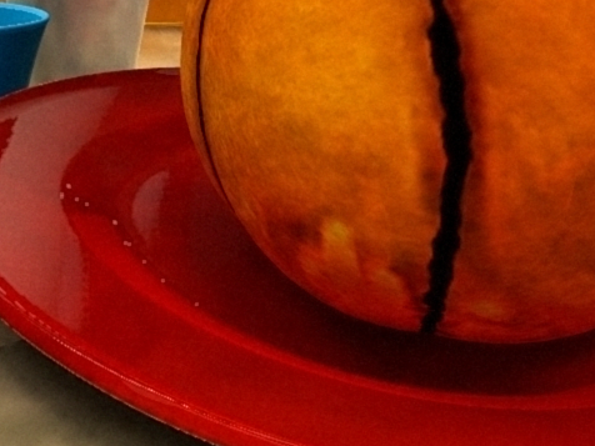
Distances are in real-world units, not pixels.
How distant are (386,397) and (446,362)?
0.107ft

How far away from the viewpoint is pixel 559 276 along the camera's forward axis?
0.283 ft

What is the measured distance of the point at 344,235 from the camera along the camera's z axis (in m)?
0.092

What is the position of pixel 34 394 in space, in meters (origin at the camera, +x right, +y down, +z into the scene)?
(-0.039, 0.026, 0.089)

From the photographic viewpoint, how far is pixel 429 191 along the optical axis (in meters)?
0.083

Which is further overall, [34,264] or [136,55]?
[136,55]

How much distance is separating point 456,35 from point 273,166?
0.109 ft

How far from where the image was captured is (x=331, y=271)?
99 mm

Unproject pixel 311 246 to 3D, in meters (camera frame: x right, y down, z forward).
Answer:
(0.002, 0.004, 0.098)

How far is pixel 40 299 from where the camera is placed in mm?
95

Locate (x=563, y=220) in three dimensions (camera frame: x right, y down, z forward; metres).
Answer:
(0.035, 0.000, 0.081)

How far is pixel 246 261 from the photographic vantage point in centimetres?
15.3

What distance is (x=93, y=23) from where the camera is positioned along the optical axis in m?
0.249

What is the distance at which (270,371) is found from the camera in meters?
0.097

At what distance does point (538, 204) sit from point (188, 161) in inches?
6.06

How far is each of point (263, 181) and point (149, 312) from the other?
30mm

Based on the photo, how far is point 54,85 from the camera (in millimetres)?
213

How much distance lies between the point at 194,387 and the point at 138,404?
0.012 metres
